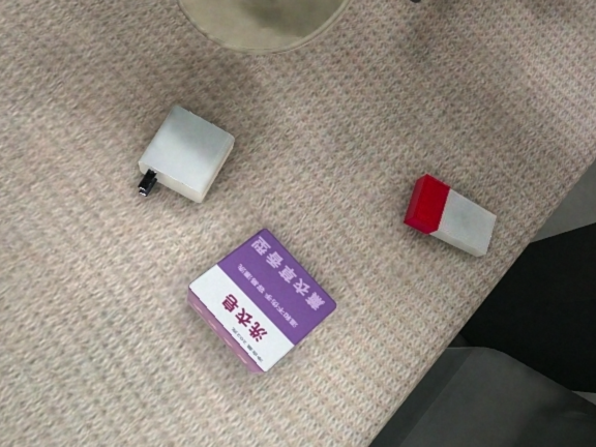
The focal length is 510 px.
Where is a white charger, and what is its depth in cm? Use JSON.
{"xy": [184, 151], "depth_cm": 35.2}
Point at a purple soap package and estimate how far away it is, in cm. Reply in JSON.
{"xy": [250, 288], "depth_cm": 31.9}
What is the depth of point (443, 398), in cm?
58.7
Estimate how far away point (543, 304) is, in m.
0.558
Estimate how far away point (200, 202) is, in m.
0.366
